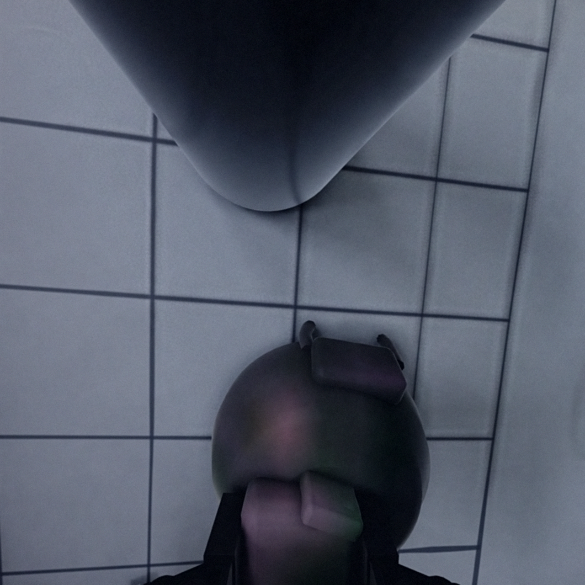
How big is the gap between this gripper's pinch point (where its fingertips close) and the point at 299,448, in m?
0.024

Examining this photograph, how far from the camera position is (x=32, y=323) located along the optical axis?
122 millimetres

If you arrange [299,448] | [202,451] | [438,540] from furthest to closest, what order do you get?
[438,540], [202,451], [299,448]

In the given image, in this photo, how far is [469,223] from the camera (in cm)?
14.3

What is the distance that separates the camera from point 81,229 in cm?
12.1

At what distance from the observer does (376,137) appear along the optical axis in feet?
0.435

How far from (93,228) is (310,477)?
0.433 feet

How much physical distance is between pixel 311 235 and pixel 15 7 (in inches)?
5.92

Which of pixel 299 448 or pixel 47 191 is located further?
pixel 47 191

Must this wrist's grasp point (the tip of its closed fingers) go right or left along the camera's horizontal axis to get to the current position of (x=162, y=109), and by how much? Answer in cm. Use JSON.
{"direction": "left", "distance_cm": 2.7}

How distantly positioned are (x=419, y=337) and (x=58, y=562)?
213 mm

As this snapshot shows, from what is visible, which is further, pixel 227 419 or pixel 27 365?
pixel 27 365

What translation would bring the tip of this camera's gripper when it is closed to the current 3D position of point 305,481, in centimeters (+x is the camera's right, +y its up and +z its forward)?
(0.2, 1.7, -0.5)

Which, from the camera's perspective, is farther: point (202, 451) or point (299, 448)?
point (202, 451)

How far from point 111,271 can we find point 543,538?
0.293 m

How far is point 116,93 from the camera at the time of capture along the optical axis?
0.117 m

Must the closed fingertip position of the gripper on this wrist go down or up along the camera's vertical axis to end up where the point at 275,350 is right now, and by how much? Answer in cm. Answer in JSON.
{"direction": "up", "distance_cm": 4.8}

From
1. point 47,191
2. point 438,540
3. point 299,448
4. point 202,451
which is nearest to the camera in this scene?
point 299,448

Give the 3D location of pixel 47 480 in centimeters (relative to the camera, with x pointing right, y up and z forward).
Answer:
(-11.7, -8.9, 13.0)

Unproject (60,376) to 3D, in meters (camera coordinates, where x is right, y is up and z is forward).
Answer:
(-0.107, -0.039, 0.126)

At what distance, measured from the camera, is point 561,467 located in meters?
0.166

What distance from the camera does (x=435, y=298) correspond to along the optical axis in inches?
5.71

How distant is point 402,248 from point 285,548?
0.418ft

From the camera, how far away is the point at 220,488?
0.100 metres

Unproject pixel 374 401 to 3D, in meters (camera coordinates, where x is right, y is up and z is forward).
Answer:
(0.029, -0.038, 0.095)

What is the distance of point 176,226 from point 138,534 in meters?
0.155

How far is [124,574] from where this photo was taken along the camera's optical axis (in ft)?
0.456
